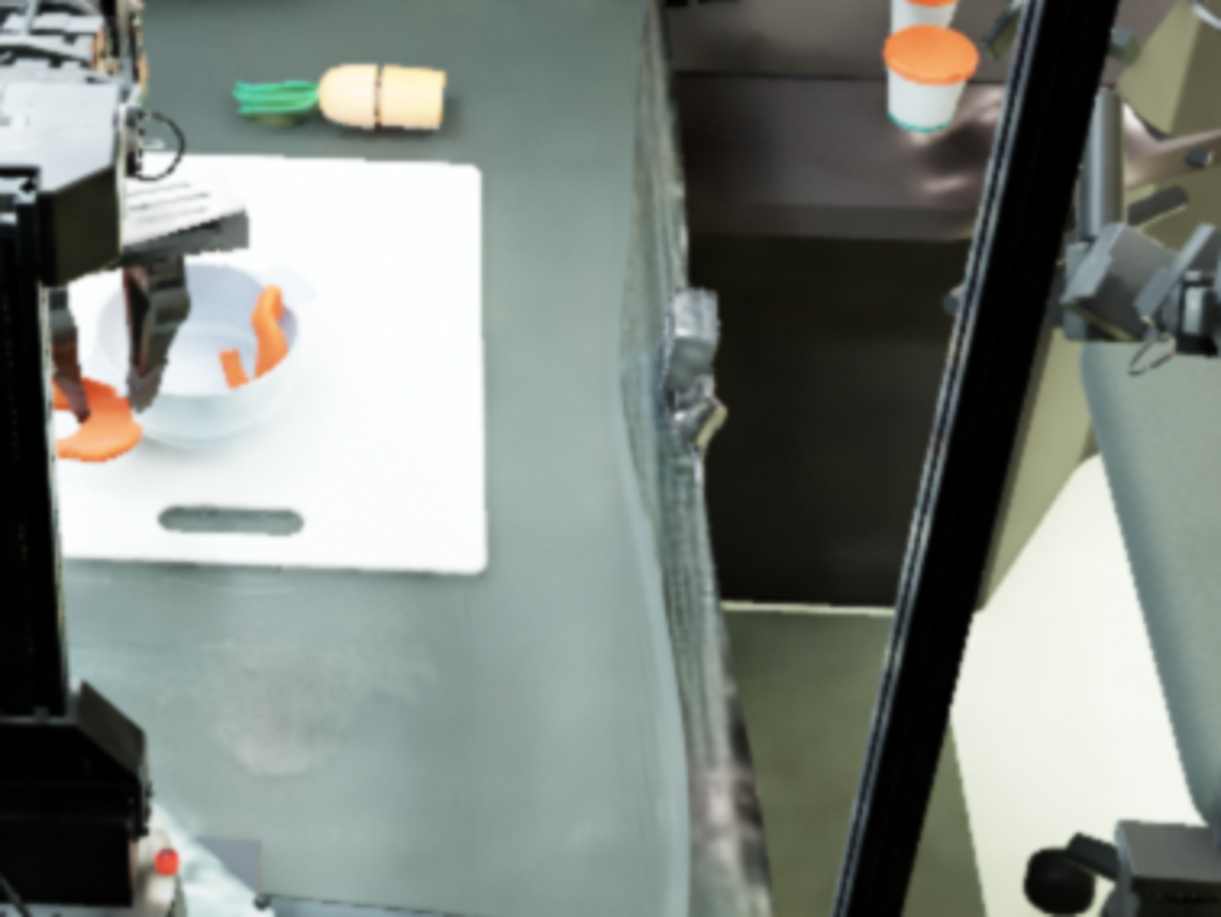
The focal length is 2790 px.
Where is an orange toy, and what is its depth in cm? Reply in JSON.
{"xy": [347, 88], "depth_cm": 180.0}
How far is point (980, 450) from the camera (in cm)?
84.1
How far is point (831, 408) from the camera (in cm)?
237.7
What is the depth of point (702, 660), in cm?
147.0
